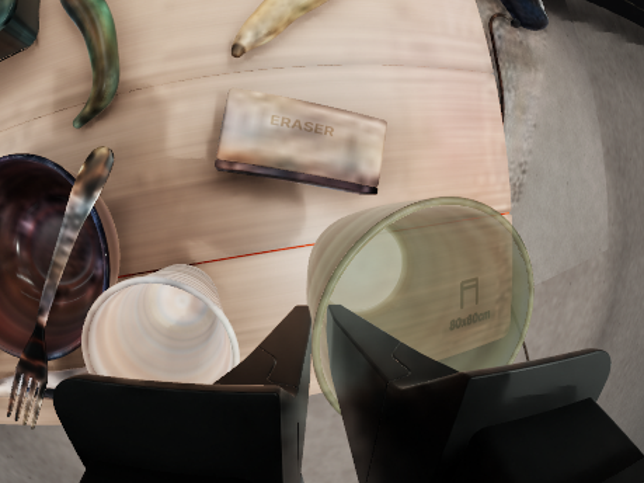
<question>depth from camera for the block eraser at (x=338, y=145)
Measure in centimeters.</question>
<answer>about 24.6 cm</answer>
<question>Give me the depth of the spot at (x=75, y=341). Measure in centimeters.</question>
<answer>about 18.2 cm</answer>
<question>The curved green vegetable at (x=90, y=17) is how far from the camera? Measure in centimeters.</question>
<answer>about 19.0 cm</answer>
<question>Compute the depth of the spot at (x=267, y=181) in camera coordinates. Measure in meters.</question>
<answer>about 0.272 m</answer>
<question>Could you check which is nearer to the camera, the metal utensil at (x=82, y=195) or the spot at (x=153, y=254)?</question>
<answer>the metal utensil at (x=82, y=195)</answer>
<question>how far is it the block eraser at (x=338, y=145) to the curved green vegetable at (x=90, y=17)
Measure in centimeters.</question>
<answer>about 22.4 cm</answer>
